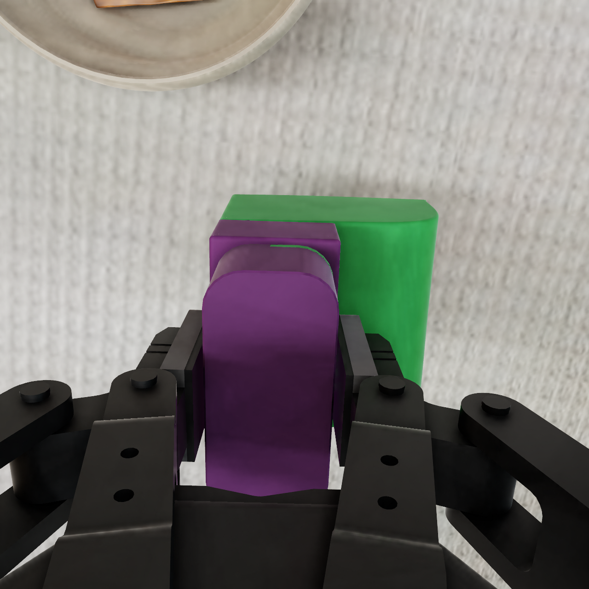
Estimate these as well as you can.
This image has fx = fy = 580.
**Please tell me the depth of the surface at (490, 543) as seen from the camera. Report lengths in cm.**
~10.1 cm

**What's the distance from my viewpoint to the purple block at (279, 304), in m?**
~0.118 m

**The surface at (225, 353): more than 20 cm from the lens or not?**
no

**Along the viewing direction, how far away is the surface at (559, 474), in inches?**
~3.5 in

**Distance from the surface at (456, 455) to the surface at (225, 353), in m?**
~0.050 m

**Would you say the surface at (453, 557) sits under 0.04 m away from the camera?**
no

